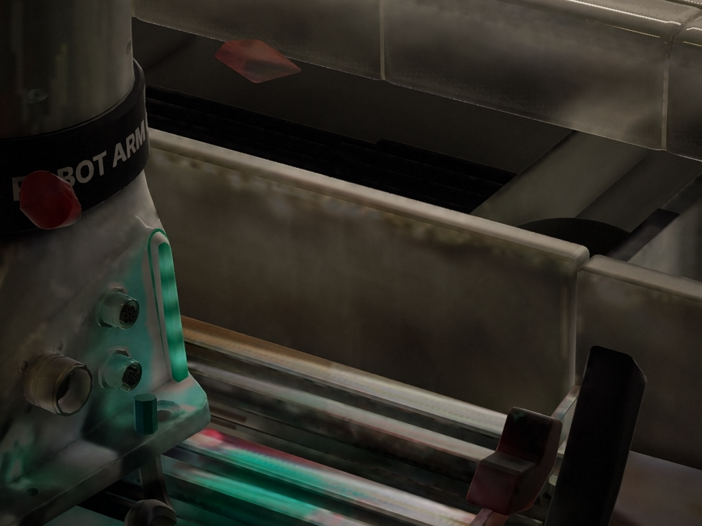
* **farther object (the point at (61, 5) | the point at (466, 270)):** The point at (466, 270).
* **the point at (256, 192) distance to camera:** 1.35 metres.
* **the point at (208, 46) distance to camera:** 1.73 metres.
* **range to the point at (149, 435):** 1.19 metres.
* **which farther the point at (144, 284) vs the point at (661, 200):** The point at (661, 200).
